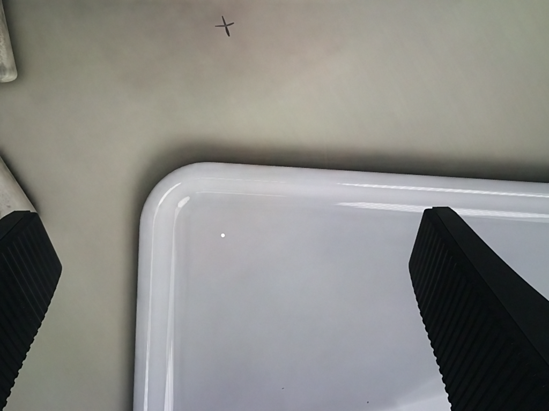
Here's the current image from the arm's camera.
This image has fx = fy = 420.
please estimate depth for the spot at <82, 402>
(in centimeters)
22.2 cm
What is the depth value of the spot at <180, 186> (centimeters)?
20.2 cm
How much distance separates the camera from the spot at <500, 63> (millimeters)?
213 mm
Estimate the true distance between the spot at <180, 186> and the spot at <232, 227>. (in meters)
0.033 m
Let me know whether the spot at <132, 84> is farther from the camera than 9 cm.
Yes
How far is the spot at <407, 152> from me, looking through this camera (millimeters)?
216 mm
